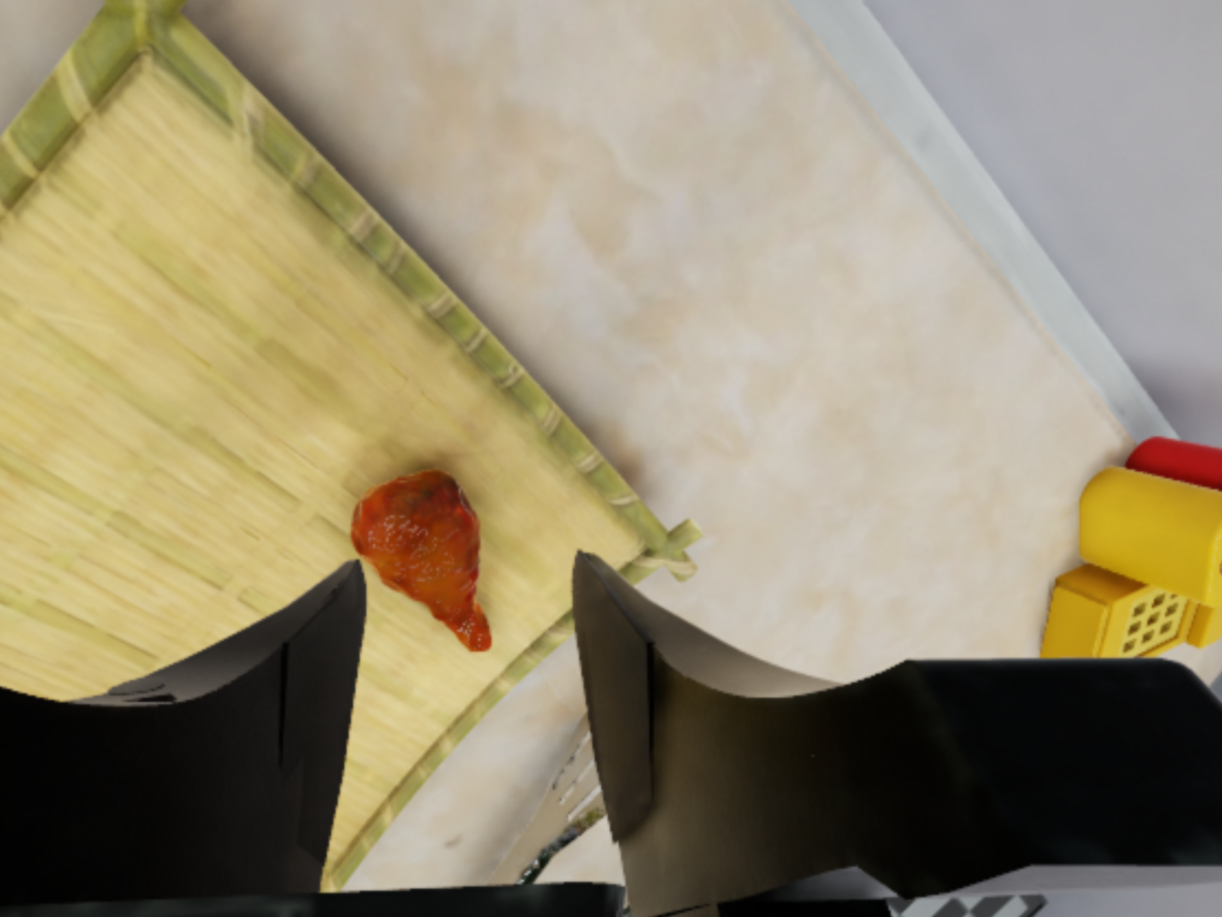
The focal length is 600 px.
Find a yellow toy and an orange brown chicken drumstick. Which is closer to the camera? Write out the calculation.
Yellow toy: at (1174, 536), depth ≈ 29.7 cm
Orange brown chicken drumstick: at (395, 531), depth ≈ 17.7 cm
Compare the depths: 17.7 < 29.7
Answer: orange brown chicken drumstick
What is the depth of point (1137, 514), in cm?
30.8
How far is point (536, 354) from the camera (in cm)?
20.4
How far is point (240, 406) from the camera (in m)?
0.174
